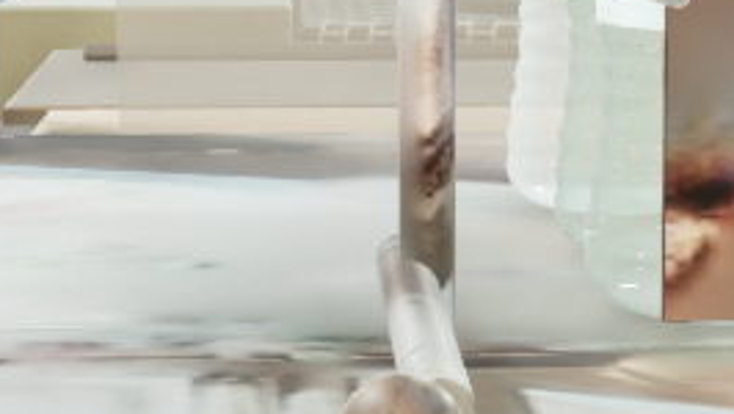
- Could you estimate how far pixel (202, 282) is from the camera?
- 57.0 cm
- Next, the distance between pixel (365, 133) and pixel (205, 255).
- 22.4 cm
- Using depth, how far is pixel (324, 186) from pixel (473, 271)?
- 13.6 cm
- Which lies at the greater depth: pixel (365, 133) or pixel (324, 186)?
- pixel (365, 133)
